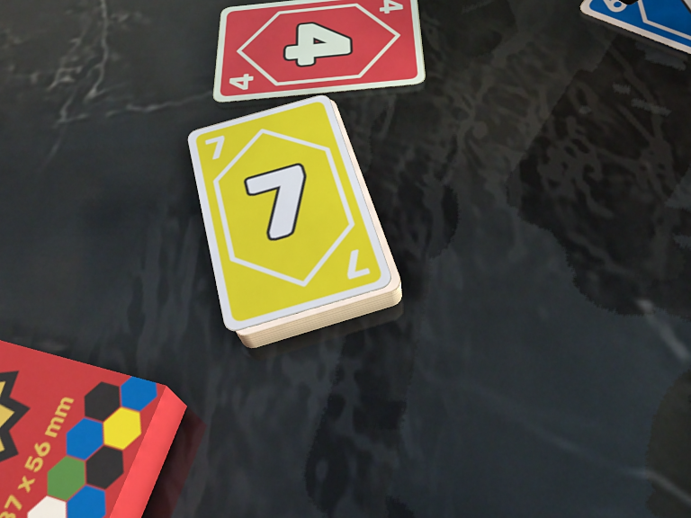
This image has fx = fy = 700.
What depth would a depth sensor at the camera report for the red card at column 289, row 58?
Around 291 millimeters.
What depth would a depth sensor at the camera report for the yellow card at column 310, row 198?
Around 243 millimeters.
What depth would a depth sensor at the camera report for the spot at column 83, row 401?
Around 205 millimeters.
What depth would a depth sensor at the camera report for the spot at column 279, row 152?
Around 255 millimeters.
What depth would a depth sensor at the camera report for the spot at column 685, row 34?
Around 273 millimeters.
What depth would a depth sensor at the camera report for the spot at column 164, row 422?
Around 208 millimeters.
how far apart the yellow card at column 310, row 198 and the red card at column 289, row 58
Around 80 millimeters.
